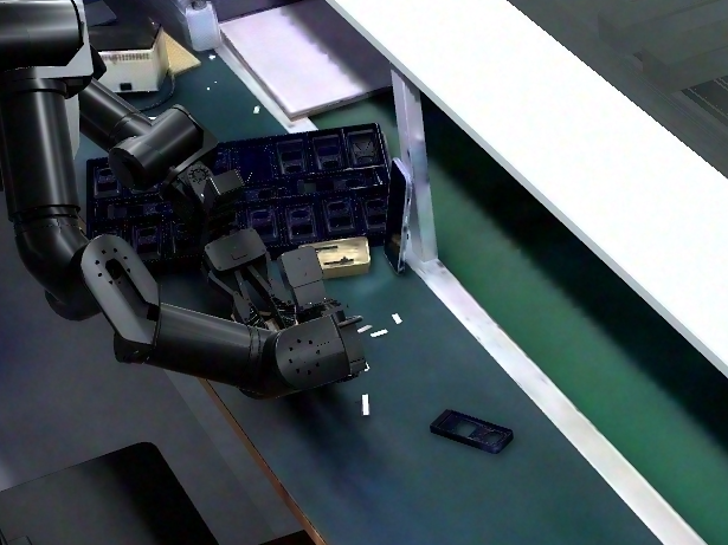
direct distance the rectangular dish at x=359, y=254–the pump bottle at x=200, y=23: 0.8 meters
viewer distance to the pump bottle at x=200, y=23: 3.8 meters
Euclidean distance point x=540, y=172 to point x=368, y=526: 0.5 meters
front-most of the rectangular dish at x=359, y=254, point x=620, y=208: point x=620, y=208
